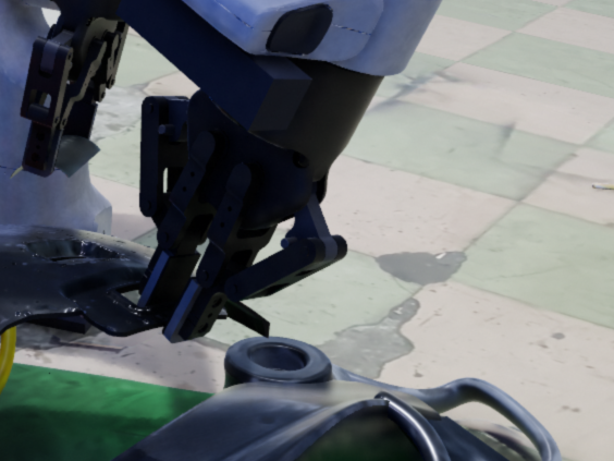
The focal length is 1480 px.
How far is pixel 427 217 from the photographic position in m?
1.76

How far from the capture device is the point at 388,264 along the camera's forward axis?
5.279 feet

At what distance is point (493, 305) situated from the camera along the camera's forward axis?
1.54m

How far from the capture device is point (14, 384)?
1.25 m

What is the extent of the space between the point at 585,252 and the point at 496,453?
0.61 meters

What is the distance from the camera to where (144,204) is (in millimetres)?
730

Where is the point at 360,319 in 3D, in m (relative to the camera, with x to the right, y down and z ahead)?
(0.053, 0.088, 1.467)

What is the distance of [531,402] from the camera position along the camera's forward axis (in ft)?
4.42

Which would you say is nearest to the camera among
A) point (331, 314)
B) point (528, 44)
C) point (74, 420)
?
point (74, 420)

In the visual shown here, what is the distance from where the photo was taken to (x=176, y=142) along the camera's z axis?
73.8cm

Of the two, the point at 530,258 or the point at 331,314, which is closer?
the point at 331,314

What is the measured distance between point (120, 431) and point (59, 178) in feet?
0.86

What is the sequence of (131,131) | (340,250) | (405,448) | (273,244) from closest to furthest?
(340,250)
(405,448)
(273,244)
(131,131)

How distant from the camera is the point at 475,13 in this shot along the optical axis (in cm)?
280.9

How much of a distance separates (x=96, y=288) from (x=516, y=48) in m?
1.94

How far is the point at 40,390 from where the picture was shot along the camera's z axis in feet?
4.08

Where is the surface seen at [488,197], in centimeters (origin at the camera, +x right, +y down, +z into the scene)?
(22.6, -4.1, 184.9)

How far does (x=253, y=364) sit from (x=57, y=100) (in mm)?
272

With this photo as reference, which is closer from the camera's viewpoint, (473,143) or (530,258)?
(530,258)

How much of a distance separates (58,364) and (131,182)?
476mm

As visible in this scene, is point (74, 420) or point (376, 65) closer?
point (376, 65)

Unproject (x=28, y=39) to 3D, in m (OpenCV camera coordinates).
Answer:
(-0.247, -0.169, 1.317)

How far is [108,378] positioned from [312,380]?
22.7 cm
